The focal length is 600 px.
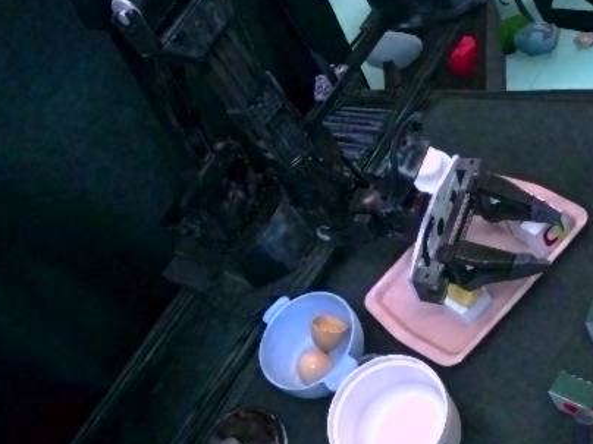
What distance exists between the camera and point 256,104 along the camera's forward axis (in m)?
0.525

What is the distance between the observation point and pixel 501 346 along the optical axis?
0.580 m

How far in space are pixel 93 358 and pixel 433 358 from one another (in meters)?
0.500

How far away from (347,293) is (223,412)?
0.679 feet

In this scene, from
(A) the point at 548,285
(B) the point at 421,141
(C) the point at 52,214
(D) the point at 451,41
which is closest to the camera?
(B) the point at 421,141

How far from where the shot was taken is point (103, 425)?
812 millimetres

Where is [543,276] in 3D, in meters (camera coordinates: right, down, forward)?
(0.247, 0.055, 0.604)

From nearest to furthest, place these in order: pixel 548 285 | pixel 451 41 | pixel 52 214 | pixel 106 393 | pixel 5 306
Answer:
pixel 548 285 → pixel 5 306 → pixel 52 214 → pixel 106 393 → pixel 451 41

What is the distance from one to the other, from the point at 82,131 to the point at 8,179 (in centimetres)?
12.7

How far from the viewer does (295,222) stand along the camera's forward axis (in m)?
0.741

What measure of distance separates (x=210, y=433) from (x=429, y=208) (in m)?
0.370

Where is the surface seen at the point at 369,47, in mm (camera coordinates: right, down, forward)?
(123, -295, 1048)

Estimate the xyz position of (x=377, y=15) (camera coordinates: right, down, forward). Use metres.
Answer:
(0.138, -0.350, 1.054)

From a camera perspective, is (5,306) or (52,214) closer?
(5,306)

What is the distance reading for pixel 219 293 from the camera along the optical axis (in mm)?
794

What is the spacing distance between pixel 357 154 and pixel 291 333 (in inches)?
12.22

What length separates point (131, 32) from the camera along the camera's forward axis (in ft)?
1.459

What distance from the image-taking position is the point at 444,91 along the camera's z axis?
34.38 inches

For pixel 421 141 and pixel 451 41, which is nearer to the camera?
pixel 421 141

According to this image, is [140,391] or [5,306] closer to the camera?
[5,306]

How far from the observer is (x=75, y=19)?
783mm

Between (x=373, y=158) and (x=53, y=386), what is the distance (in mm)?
533

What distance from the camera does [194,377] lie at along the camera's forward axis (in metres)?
0.781
